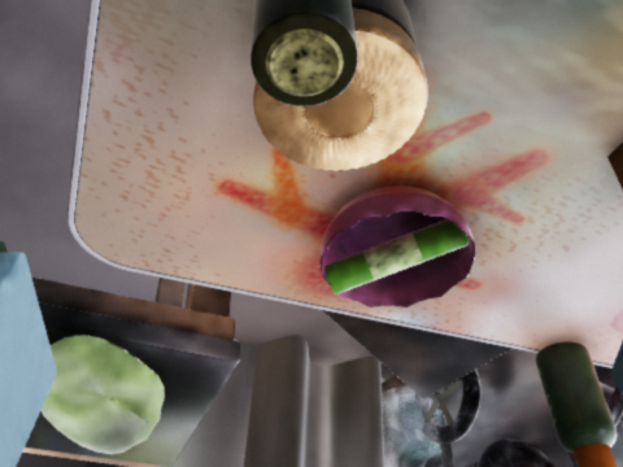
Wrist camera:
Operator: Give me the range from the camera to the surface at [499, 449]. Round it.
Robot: The surface at [499, 449] sits about 154 cm away.
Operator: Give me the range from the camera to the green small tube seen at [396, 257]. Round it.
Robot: The green small tube seen at [396, 257] sits about 28 cm away.
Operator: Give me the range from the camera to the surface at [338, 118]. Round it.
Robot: The surface at [338, 118] sits about 19 cm away.
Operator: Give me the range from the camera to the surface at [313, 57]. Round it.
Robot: The surface at [313, 57] sits about 14 cm away.
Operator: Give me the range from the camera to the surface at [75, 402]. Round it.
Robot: The surface at [75, 402] sits about 52 cm away.
